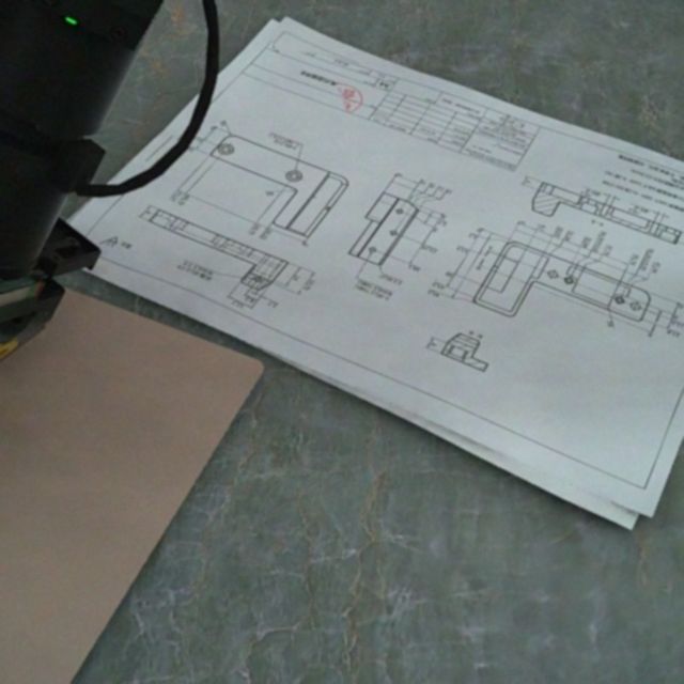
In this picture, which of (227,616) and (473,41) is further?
(473,41)

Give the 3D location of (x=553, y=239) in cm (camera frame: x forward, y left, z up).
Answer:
(51.6, -10.3, 5.0)

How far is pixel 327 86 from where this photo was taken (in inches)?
23.03

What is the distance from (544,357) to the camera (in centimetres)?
46.9

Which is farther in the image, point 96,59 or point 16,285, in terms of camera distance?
point 16,285

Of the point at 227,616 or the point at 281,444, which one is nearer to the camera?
the point at 227,616

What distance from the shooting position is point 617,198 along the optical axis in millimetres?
535

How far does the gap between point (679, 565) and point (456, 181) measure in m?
0.23

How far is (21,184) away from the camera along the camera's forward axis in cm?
35.9

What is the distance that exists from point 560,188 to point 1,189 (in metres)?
0.29

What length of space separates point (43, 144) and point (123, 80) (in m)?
0.04

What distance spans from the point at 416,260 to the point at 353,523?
0.14 meters

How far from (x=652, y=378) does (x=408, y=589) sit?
0.491ft

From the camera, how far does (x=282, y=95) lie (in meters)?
0.58

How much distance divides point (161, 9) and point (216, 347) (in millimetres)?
263

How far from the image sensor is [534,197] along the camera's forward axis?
53.4 centimetres

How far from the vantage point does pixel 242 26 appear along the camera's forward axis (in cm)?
62.2

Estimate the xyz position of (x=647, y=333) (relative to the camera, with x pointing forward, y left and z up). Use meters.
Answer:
(0.481, -0.139, 0.004)

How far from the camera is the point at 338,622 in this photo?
39.3cm

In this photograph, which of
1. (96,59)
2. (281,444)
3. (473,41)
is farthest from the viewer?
(473,41)

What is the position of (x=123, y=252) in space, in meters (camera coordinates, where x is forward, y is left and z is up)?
(0.501, 0.104, 0.042)

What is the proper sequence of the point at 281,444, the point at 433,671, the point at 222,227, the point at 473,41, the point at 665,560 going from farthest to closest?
the point at 473,41 > the point at 222,227 > the point at 281,444 > the point at 665,560 > the point at 433,671

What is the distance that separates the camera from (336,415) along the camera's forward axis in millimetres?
451
